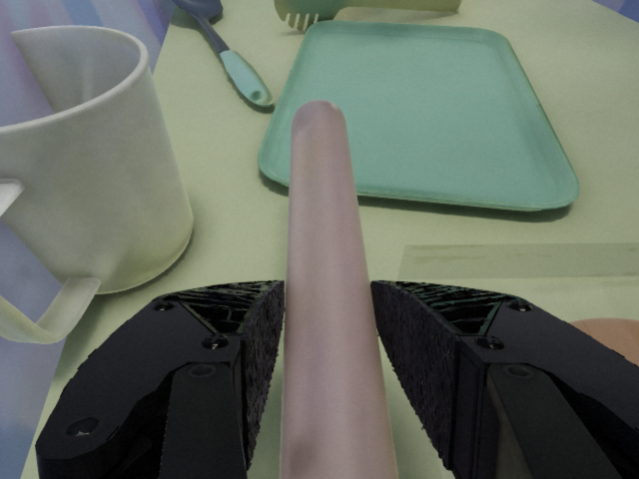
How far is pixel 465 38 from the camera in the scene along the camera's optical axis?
1.434 feet

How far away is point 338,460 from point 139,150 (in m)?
0.142

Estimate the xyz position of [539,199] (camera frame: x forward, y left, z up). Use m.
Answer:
(0.255, -0.148, 0.027)

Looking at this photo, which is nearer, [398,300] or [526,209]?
[398,300]

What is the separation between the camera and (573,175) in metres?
0.256

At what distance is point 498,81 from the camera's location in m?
0.369

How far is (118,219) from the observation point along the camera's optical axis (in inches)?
6.47

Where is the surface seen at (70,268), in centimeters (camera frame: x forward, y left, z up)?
(17.5, 12.1, -1.4)

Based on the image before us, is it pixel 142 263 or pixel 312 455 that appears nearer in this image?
pixel 312 455

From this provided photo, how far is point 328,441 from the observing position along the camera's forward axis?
86 mm

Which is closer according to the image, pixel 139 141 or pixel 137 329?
pixel 137 329

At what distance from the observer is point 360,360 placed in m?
0.101

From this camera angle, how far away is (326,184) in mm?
147

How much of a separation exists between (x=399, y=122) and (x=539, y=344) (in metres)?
0.279

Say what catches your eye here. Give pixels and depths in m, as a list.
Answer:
- green plastic tray [428,138]: 0.301 m
- white mug [103,190]: 0.151 m
- pink rolling pin [332,404]: 0.091 m

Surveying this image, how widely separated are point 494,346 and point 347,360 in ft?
0.149

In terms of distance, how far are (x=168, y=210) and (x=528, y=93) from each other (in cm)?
32.3

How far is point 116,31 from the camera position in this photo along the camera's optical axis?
175mm
